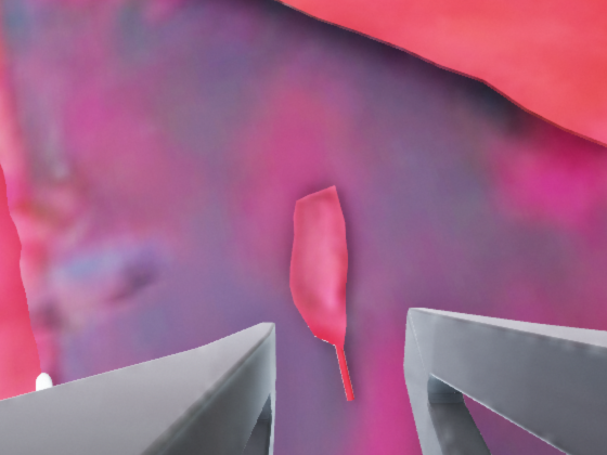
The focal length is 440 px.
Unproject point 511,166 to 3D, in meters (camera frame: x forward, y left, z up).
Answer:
(0.132, -0.062, 0.018)

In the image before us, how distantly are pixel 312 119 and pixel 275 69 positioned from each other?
0.075 ft

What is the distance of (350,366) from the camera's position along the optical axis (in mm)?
119

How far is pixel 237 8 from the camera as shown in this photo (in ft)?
0.505

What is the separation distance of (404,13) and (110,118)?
101mm

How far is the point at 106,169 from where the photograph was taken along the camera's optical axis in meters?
0.140

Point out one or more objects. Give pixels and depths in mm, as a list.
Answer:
- small red fabric scrap (318, 281): 123 mm

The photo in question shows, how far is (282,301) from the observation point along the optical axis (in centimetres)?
12.5

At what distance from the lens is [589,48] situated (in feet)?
0.423

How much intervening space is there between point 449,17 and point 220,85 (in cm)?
7.5

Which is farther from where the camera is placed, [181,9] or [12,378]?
[181,9]

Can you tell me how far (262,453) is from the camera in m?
0.067

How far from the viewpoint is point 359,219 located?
131 mm

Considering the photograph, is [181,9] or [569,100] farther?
[181,9]

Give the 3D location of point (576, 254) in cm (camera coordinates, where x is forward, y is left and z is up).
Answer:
(12.4, -7.6, -0.7)

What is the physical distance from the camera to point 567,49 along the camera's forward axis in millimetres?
129

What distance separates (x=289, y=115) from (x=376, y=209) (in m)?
0.042
